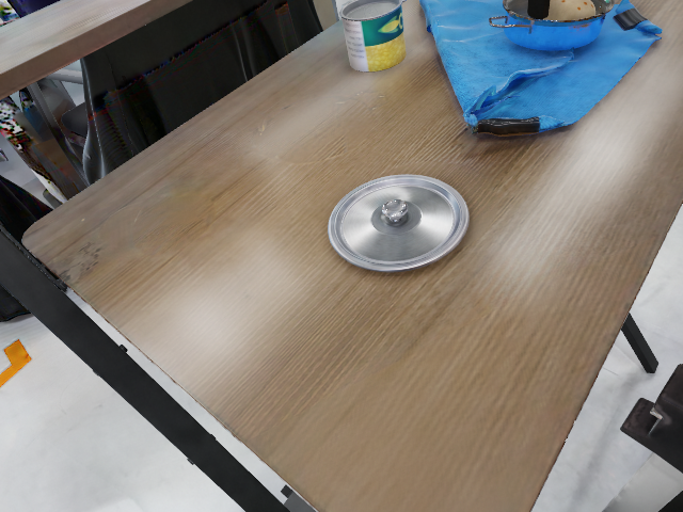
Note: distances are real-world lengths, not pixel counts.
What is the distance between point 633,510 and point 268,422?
8.27 inches

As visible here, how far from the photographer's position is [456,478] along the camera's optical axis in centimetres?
20.6

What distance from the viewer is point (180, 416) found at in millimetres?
447

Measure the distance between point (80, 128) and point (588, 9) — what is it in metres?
1.102

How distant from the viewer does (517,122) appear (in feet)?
1.175

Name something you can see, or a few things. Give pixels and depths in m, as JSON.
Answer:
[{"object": "tin can", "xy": [377, 41], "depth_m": 0.469}, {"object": "blue pot", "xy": [521, 30], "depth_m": 0.432}, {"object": "silver pot lid", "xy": [381, 236], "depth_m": 0.315}]

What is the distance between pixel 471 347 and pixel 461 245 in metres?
0.076

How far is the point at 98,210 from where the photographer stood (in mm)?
413

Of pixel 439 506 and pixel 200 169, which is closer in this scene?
pixel 439 506

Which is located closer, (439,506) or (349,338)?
(439,506)

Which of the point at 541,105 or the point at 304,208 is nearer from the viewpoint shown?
the point at 304,208

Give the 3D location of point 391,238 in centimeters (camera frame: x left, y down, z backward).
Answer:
(-3.4, -1.2, -31.2)

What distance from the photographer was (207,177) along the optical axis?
41.5 centimetres

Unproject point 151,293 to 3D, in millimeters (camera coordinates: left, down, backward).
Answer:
(135, 27, -326)

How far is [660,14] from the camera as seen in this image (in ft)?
1.509

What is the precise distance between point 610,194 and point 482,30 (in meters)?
0.283

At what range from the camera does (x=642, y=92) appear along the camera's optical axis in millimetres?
376

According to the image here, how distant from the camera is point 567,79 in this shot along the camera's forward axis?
0.402m
